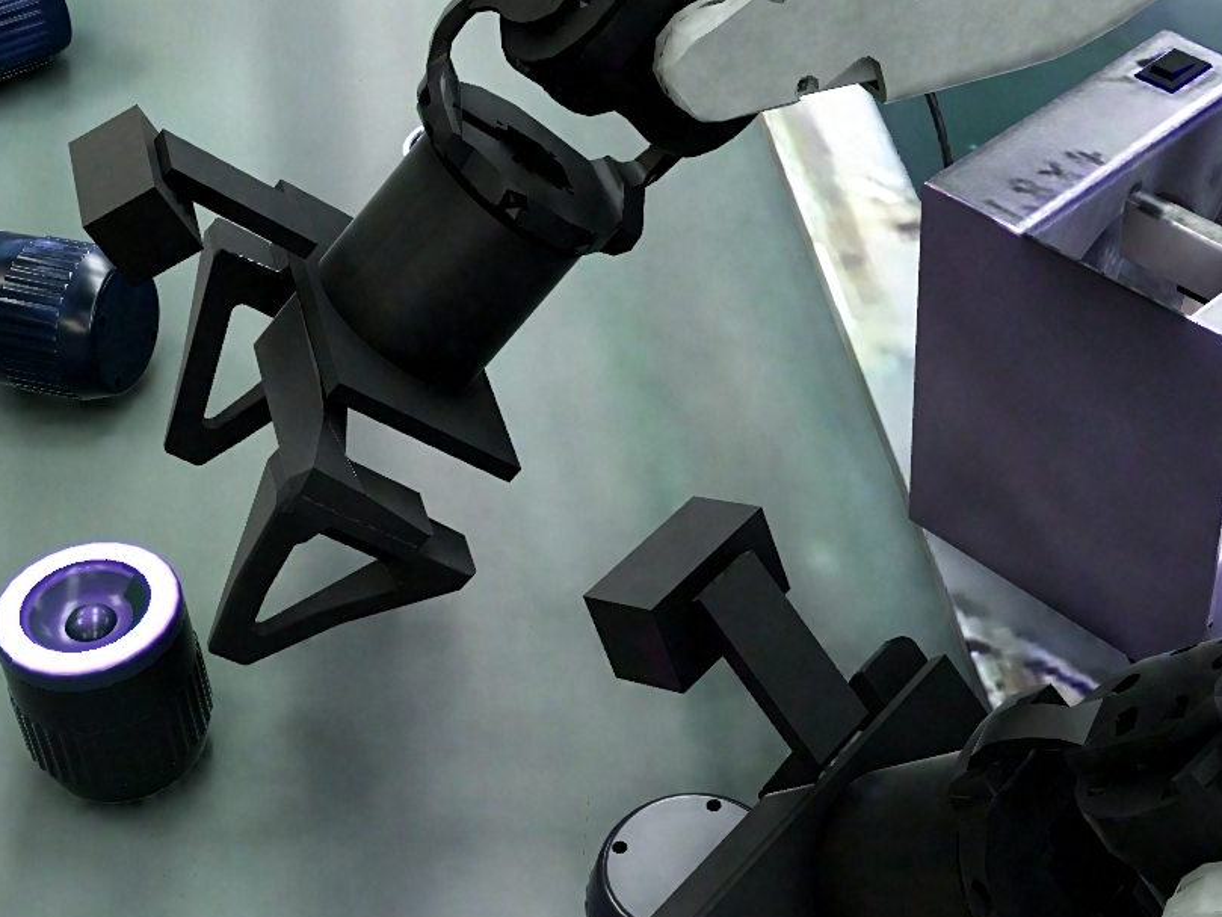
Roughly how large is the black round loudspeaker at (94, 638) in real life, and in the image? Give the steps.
Real size ≈ 8.1 cm
Edge pixels: (67, 548), (142, 797)
Size in the image = √((142 − 67)² + (797 − 548)²) = 260 px
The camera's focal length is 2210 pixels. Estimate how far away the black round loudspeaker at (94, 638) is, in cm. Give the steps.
Distance = focal length × real size / size in the image = 2210 × 8.1 / 260 = 68.8 cm
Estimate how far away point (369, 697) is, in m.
0.725
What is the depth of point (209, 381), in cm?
70.2
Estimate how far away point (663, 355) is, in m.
0.852
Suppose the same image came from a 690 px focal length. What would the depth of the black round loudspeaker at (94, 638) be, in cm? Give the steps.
Distance = focal length × real size / size in the image = 690 × 8.1 / 260 = 21.5 cm
